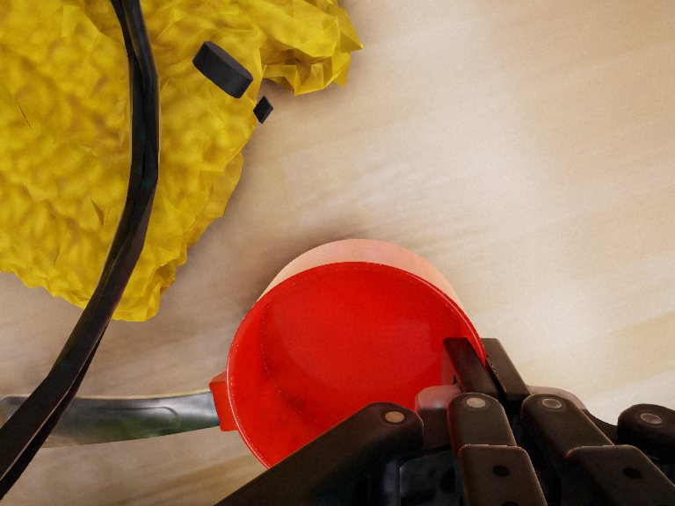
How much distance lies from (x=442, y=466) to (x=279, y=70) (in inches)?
4.89

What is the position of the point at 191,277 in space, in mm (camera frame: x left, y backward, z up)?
(51, -198, -8)

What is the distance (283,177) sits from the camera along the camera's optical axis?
0.638 ft

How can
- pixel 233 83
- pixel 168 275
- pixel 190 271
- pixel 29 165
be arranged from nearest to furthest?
pixel 233 83, pixel 29 165, pixel 168 275, pixel 190 271

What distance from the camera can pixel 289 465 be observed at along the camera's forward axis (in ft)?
0.329

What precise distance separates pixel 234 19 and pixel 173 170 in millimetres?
43

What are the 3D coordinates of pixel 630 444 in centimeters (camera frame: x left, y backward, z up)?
(-5.9, -11.3, -3.8)

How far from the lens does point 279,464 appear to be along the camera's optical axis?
10.1 centimetres

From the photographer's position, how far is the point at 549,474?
4.71 inches

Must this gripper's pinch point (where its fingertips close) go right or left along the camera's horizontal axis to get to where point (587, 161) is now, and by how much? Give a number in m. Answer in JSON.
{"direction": "right", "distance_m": 0.054}

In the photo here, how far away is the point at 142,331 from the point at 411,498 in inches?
4.77

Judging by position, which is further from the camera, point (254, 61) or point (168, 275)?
point (168, 275)

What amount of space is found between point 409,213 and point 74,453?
0.150m

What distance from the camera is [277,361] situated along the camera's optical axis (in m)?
0.190

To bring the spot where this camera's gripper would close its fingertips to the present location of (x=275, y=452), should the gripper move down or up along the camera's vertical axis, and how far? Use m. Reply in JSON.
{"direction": "down", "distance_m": 0.025}

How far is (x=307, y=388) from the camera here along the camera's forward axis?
192mm

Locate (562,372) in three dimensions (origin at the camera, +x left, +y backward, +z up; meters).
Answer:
(-0.092, -0.231, -0.049)

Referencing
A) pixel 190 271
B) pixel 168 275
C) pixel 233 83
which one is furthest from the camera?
pixel 190 271

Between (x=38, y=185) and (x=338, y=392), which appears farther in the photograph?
(x=338, y=392)

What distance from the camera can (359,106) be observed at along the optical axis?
0.193 m

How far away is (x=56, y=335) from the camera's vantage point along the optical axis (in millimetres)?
195

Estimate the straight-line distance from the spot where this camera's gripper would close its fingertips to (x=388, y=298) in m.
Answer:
0.033

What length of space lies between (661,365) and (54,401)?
0.235m

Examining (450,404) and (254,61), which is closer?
(450,404)

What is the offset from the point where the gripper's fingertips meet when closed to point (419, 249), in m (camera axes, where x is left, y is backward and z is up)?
(0.009, -0.041, 0.036)

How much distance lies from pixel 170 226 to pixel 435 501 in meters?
0.090

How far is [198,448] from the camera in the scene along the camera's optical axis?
0.213 metres
